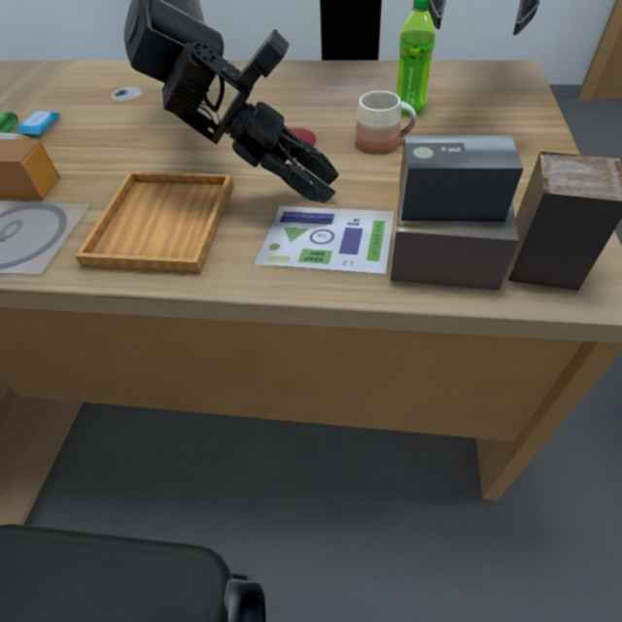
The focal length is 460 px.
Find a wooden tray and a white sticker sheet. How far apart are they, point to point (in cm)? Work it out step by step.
Wooden tray: at (111, 211), depth ≈ 76.4 cm
White sticker sheet: at (289, 248), depth ≈ 70.9 cm
Difference across the image ≈ 30.7 cm
Depth difference = 76.4 - 70.9 = 5.5 cm
Total distance = √(difference across the image² + depth difference²) = √(30.7² + 5.5²) = 31.2 cm
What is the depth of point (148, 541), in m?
0.773
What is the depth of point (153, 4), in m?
0.611
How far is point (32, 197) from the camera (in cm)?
82.4
